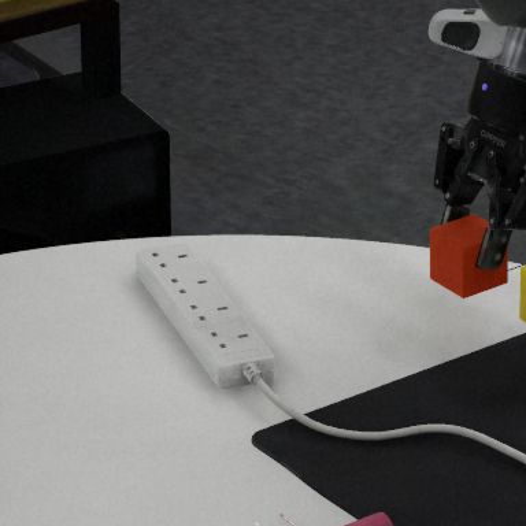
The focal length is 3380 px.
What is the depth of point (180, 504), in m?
2.69
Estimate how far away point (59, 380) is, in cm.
287.0
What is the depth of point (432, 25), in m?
2.87
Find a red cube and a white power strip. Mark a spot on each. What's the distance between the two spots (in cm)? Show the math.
Red cube: pixel (448, 251), depth ≈ 292.2 cm
White power strip: pixel (221, 356), depth ≈ 286.2 cm
Offset across the image ≈ 21.3 cm
Depth offset = 292.2 - 286.2 = 6.0 cm
Total distance = √(offset across the image² + depth offset²) = √(21.3² + 6.0²) = 22.1 cm
